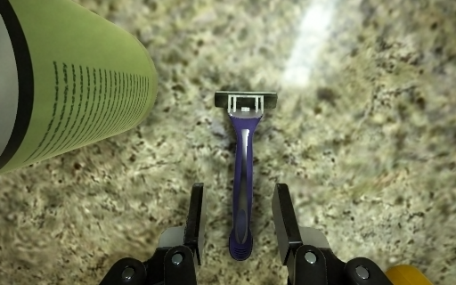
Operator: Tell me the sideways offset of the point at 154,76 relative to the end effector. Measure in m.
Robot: Just about 0.051 m left.
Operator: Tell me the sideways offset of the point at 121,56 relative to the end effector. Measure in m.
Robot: Just about 0.054 m left.
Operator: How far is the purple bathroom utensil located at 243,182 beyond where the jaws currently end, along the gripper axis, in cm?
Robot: 0.7 cm forward.
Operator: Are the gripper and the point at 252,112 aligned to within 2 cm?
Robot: No.
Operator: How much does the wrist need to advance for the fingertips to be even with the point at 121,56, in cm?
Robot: Looks like 1.2 cm.
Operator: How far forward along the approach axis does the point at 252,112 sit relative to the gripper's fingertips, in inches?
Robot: Looks like 1.2 in.
